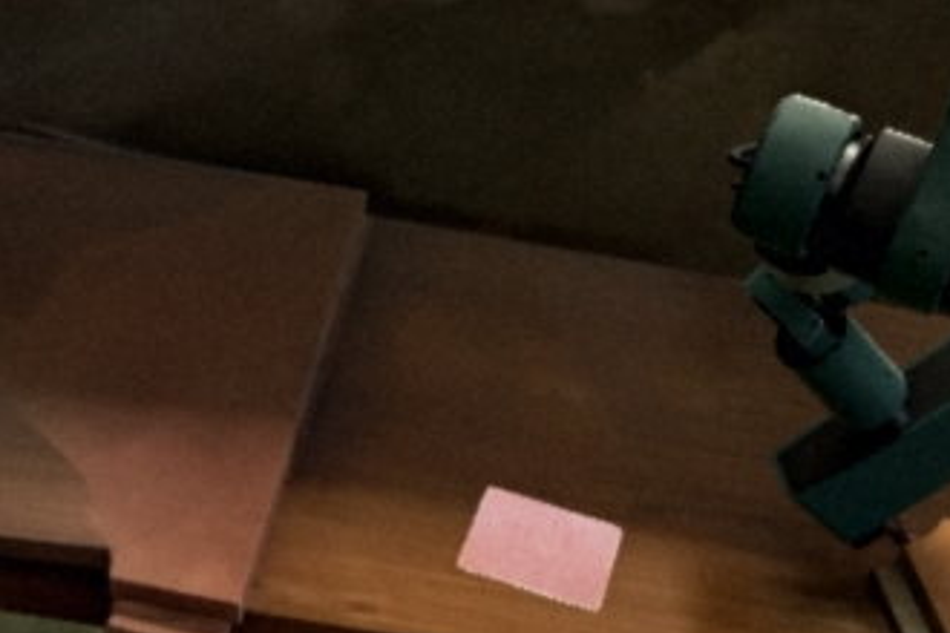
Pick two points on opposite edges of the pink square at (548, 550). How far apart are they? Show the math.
True span ~ 9.7 cm
Edges: (472, 525), (610, 570)
Apparent span = sqrt((610 - 472)**2 + (570 - 525)**2) = 145 px
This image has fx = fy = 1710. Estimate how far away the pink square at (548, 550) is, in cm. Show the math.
Depth = focal length * true span / apparent span = 1710 * 9.7 / 145 = 114.4 cm
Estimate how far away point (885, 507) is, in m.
1.117
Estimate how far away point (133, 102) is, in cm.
138.1
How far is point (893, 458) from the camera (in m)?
1.078
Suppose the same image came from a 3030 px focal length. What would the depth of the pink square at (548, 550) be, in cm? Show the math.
Depth = focal length * true span / apparent span = 3030 * 9.7 / 145 = 202.7 cm
